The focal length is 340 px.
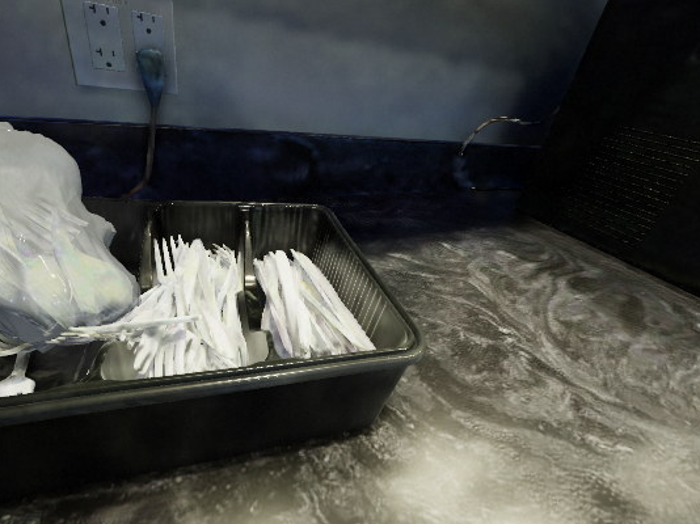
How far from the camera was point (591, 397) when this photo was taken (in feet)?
1.045

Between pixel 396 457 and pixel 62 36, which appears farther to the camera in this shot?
pixel 62 36

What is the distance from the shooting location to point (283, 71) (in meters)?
0.492

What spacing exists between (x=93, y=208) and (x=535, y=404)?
0.424 meters

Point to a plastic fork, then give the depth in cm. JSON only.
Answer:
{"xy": [26, 347], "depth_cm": 20.9}

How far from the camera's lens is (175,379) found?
15.9 centimetres

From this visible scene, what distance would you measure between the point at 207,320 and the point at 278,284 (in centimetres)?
9.1

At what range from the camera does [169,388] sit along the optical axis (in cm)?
15.4

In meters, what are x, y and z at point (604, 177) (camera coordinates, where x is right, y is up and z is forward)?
(0.435, 0.147, 0.611)

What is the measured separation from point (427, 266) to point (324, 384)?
0.305 meters

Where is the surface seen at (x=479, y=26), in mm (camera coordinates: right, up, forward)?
(233, 432, 626)

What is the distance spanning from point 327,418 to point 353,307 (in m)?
0.094

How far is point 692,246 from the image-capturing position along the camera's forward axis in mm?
535

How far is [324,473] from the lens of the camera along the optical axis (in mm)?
215

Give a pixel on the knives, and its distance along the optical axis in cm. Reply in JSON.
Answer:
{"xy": [303, 315], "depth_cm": 27.0}

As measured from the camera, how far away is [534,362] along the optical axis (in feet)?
1.127

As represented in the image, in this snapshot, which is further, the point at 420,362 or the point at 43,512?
the point at 420,362

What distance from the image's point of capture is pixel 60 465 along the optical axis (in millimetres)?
165

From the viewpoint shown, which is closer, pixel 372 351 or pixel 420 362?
pixel 372 351
